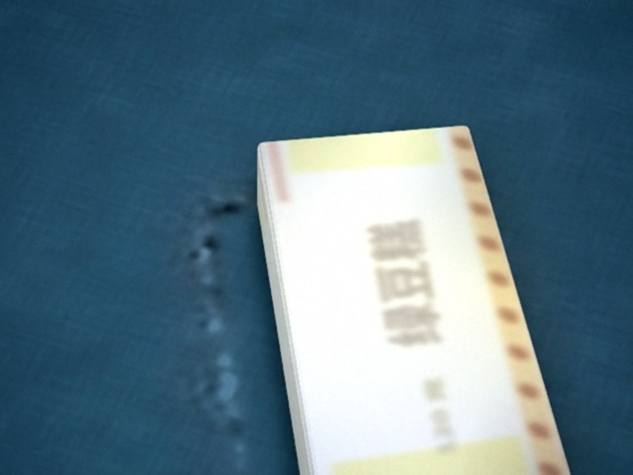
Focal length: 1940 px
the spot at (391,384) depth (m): 0.44
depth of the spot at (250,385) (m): 0.47
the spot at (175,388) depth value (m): 0.47
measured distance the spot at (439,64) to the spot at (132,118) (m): 0.09
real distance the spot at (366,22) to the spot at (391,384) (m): 0.15
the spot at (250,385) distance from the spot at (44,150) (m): 0.09
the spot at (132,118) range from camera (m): 0.52
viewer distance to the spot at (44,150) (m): 0.51
